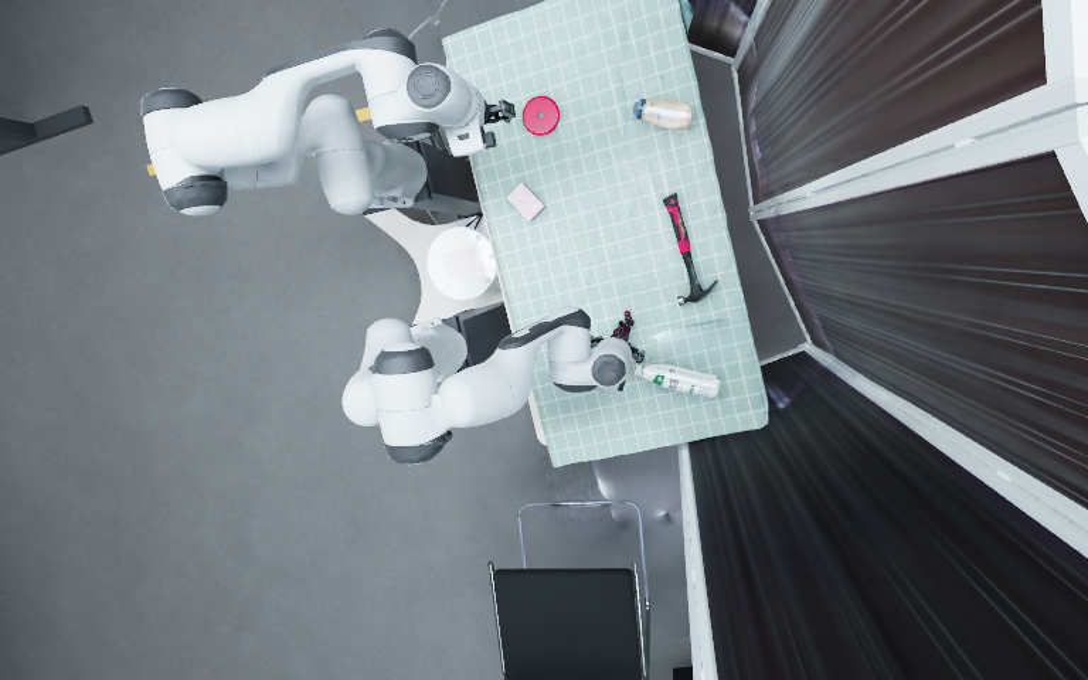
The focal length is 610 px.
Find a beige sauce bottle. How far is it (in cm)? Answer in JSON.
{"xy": [683, 116], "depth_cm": 148.2}
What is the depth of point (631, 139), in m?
1.554
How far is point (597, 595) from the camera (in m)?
2.025
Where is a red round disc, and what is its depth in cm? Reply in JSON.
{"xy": [541, 106], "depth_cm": 157.1}
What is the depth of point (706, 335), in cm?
160.0
